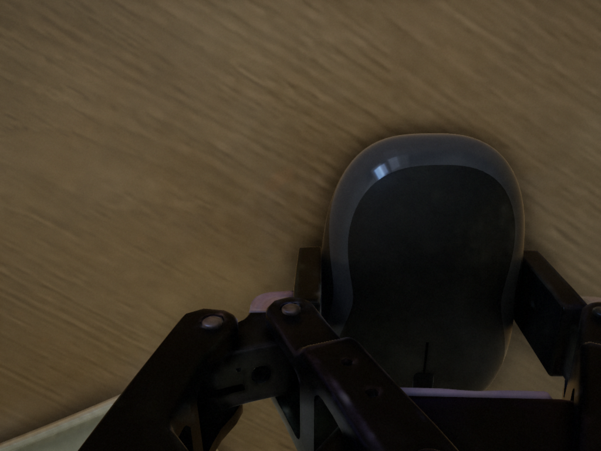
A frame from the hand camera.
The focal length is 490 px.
Measure the straight-line distance from pixel column 274, row 237 to pixel column 17, row 193. (Unit: millimeters) Leave out the unit. -> 89
Tell me the distance from the camera to pixel column 499, row 127. (Unit: millimeters) Leave out the unit. -> 151
What distance is pixel column 503, row 381 from the camera at? (Unit: millimeters) Leave out the unit. -> 186
Could you check which is nearer to the camera, pixel column 109, row 83 or pixel column 168, row 302? -> pixel column 109, row 83
Work out how far pixel column 17, row 193 is from the camera's viewpoint. (Unit: millimeters) Leave out the unit. -> 168
Distance between pixel column 168, row 302 and pixel column 345, row 154 please
(Unit: millimeters) Leave out the unit. -> 84
How far from the camera would you say pixel column 345, row 154 is? (Unit: millimeters) Leave out the unit. -> 157
is pixel column 274, row 237 further away than 400 mm from cam
True or false? -> false
